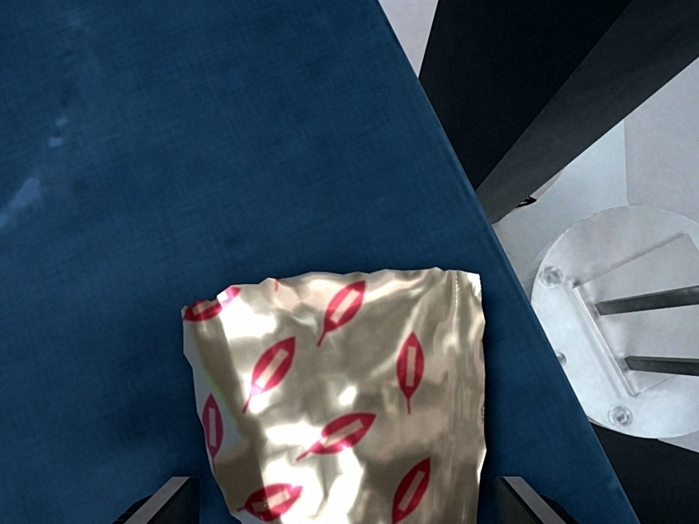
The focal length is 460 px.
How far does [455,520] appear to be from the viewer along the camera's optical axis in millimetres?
129

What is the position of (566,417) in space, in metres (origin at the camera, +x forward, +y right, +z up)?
(0.151, 0.071, -0.051)

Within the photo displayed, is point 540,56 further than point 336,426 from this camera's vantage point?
Yes

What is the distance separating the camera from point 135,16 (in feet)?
0.577

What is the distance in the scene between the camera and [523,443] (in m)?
0.149

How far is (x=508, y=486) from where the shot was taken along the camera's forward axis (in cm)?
12.2

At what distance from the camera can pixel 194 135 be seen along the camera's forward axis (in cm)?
16.8

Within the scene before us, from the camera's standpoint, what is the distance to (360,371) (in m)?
0.120

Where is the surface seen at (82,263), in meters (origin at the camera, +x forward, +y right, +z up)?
(0.159, -0.091, -0.001)

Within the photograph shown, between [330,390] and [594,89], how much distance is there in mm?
301

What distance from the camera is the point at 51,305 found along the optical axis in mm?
157

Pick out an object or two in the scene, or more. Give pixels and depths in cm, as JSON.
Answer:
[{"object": "gold packet", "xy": [295, 366], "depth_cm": 11.8}]

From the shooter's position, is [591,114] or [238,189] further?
[591,114]

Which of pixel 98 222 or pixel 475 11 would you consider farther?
pixel 475 11

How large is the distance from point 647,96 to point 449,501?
405 millimetres

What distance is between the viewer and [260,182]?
16.5cm

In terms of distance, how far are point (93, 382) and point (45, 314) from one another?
29mm

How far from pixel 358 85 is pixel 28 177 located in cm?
12.1
